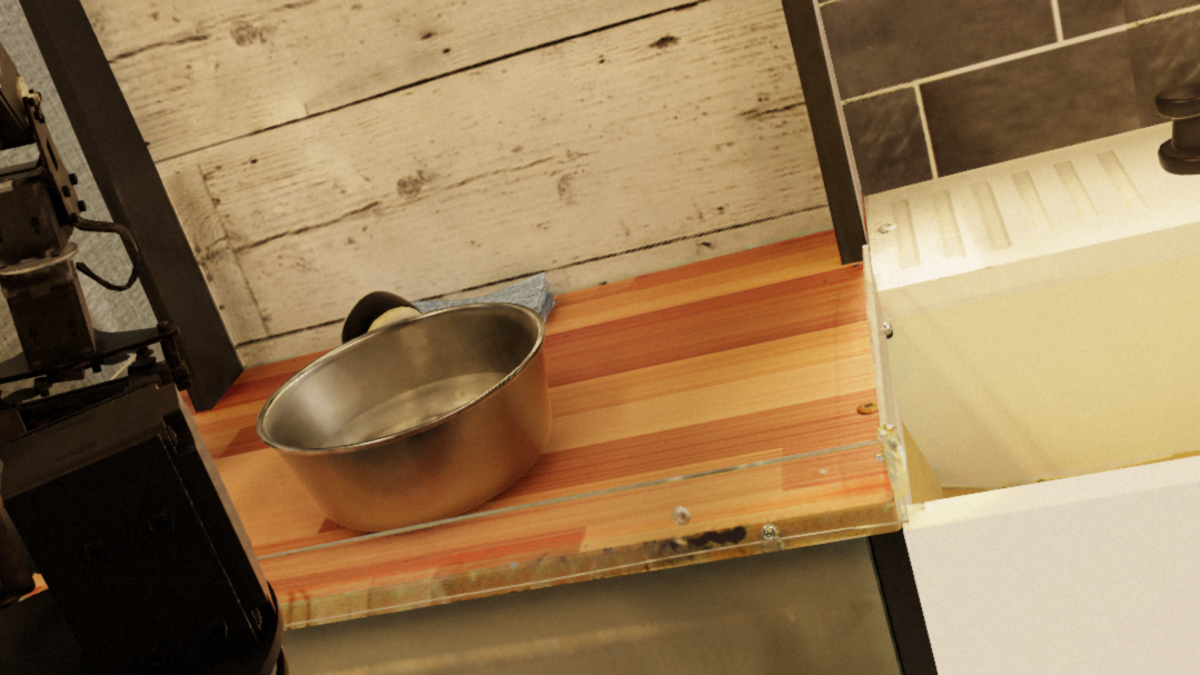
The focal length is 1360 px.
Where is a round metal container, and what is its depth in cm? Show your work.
Pixel: (367, 452)
Edge pixels: (291, 471), (546, 369)
Size in the image = sqrt((546 - 291)**2 + (471 - 369)**2) = 275 px
True size ~ 10.2 cm
Depth = focal length * true size / size in the image = 1360 * 10.2 / 275 = 50.4 cm
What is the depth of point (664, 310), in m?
0.61
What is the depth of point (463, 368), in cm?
58.0
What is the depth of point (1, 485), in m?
0.24
